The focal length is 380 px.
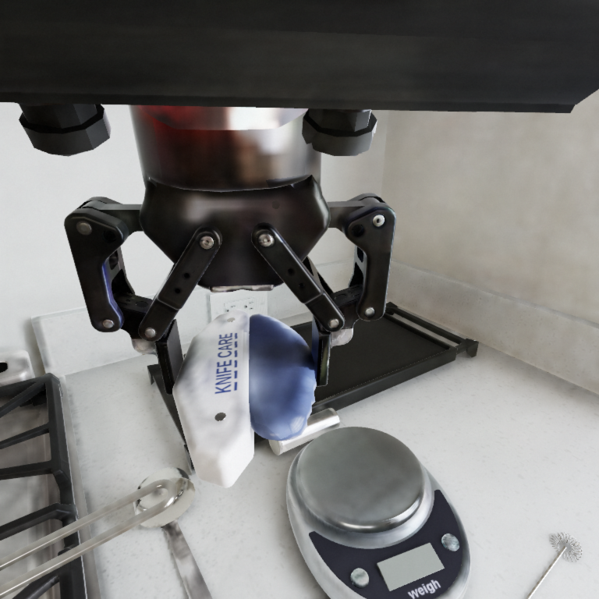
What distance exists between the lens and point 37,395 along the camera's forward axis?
1.712ft

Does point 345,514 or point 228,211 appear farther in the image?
point 345,514

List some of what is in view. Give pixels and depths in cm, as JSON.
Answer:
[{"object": "knife sharpener", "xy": [217, 370], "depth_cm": 20.9}, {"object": "little whisk", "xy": [544, 577], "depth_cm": 32.9}, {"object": "silver kitchen scale", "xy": [366, 546], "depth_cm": 33.4}]

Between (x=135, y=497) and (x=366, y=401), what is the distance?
391mm

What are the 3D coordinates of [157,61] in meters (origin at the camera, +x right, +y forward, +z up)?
(-0.022, 0.060, 0.038)

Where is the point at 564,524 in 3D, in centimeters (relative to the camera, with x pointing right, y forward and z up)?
(26.4, 37.9, -22.4)

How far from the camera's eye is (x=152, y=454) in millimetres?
459

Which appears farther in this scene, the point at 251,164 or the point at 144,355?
the point at 144,355

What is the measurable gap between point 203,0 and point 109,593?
415 millimetres

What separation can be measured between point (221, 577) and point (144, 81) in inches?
15.21

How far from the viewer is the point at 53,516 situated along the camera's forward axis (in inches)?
13.27

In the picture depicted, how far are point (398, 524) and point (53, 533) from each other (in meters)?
0.274

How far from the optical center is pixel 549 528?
14.78 inches

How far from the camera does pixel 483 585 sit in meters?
0.326

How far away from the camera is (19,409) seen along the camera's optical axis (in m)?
0.529

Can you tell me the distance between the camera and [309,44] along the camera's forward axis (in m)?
0.060

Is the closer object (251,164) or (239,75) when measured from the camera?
(239,75)

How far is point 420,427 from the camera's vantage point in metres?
0.509
